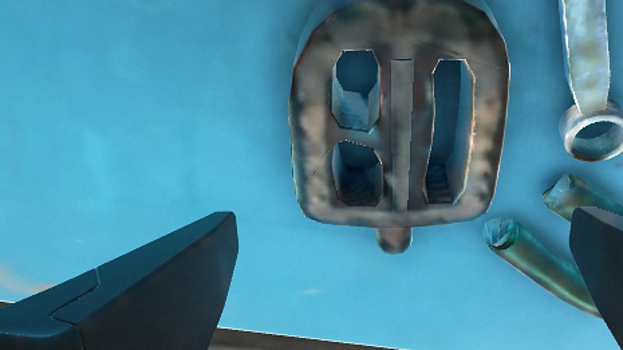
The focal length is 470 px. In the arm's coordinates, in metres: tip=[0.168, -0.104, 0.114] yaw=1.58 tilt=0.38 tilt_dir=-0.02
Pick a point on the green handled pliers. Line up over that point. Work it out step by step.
Green handled pliers: at (509, 231)
Spot straight below the gripper: (396, 134)
Error right in the picture ≈ 0.046 m
Error up in the picture ≈ -0.059 m
Picture right, in the arm's axes = (cos(yaw), sin(yaw)) = (cos(1.58), sin(1.58)) = (-0.009, 1.000)
Picture up, in the arm's axes = (-sin(yaw), cos(yaw)) = (-1.000, -0.009)
Move = error right × picture right + error up × picture up = 0.046 × (-0.009, 1.000) + (-0.059) × (-1.000, -0.009) = (0.059, 0.047) m
New position = tip + move = (0.168, -0.104) + (0.059, 0.047) = (0.227, -0.057) m
Length of the move = √(0.059² + 0.047²) = 0.075 m
Already lined up (within 0.02 m)? 0.075 ≥ 0.02, so no
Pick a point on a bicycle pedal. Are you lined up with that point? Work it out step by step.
Bicycle pedal: at (430, 0)
Spot straight below the gripper: (396, 134)
Error right in the picture ≈ 0.006 m
Error up in the picture ≈ 0.040 m
Picture right, in the arm's axes = (cos(yaw), sin(yaw)) = (cos(1.58), sin(1.58)) = (-0.009, 1.000)
Picture up, in the arm's axes = (-sin(yaw), cos(yaw)) = (-1.000, -0.009)
Move = error right × picture right + error up × picture up = 0.006 × (-0.009, 1.000) + 0.040 × (-1.000, -0.009) = (-0.040, 0.006) m
New position = tip + move = (0.168, -0.104) + (-0.040, 0.006) = (0.128, -0.098) m
Length of the move = √((-0.040)² + 0.006²) = 0.040 m
Lined up (within 0.02 m)? 0.040 ≥ 0.02, so no
